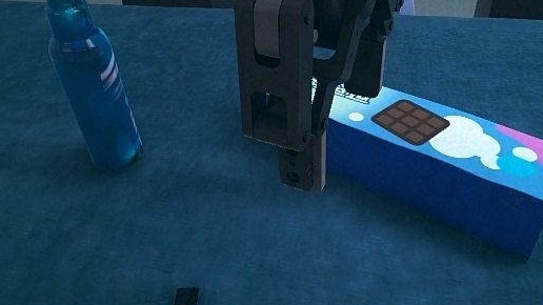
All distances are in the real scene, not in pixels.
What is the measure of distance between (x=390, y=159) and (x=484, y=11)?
40.8 centimetres

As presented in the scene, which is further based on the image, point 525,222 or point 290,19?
point 525,222

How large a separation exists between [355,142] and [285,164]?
0.116 m

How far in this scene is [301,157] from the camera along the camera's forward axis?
213 mm

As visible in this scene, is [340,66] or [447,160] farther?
[447,160]

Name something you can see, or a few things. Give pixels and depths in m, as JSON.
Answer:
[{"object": "cookie box", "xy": [384, 146], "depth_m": 0.310}, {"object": "blue bottle", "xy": [96, 102], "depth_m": 0.328}]

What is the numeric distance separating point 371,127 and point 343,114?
0.023m

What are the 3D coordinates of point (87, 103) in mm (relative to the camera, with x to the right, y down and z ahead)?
(-121, -32, 327)

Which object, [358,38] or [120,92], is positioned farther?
[120,92]

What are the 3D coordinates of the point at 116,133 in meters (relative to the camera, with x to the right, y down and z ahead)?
(-0.109, -0.014, 0.348)

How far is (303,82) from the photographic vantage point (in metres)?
0.171

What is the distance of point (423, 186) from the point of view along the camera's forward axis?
0.310m

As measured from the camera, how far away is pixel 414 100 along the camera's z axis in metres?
0.336

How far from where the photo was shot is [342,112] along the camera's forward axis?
0.330m

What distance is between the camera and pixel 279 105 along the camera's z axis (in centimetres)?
20.1

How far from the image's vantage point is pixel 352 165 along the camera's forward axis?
33.9cm

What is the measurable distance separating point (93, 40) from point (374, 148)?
0.623 feet

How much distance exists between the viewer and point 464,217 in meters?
0.303
